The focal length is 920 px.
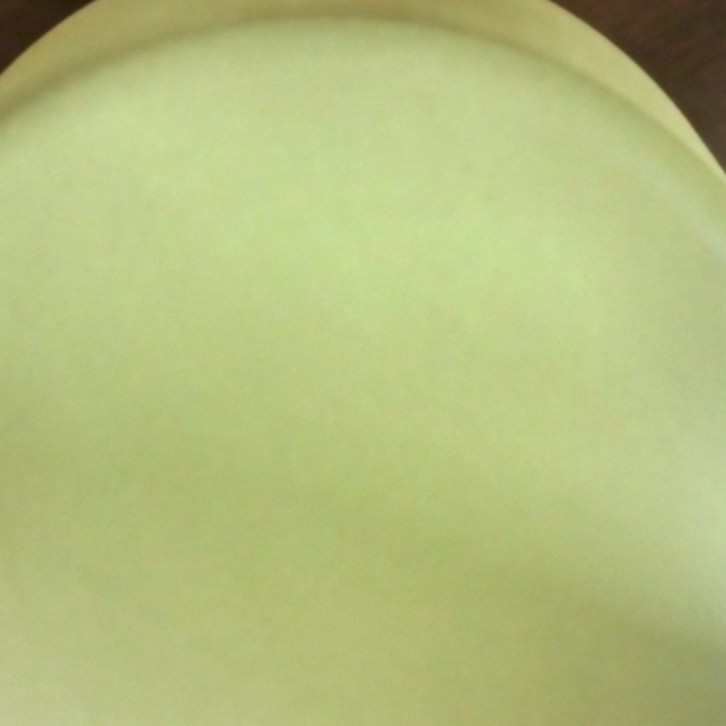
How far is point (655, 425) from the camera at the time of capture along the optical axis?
7.5cm

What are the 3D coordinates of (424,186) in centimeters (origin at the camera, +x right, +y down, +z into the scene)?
(0.5, -1.3, 6.9)

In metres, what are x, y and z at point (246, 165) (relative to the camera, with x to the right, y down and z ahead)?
(-0.009, -0.015, 0.069)

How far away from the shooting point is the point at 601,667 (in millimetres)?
80

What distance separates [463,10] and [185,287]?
0.108 ft

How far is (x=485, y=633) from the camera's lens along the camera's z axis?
7.9 cm

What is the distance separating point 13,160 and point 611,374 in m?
0.049

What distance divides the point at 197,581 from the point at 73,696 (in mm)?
16

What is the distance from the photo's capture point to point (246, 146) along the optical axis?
0.068m

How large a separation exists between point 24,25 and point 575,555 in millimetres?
134

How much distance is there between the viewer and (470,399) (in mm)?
74

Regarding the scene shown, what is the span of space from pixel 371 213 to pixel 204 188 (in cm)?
1.3

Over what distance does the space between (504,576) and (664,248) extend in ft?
0.098

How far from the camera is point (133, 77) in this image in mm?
67

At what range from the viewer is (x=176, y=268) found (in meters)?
0.071

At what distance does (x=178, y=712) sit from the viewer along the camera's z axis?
81 millimetres

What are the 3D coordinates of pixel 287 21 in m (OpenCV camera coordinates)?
(-0.006, -0.025, 0.068)

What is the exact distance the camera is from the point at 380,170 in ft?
0.226
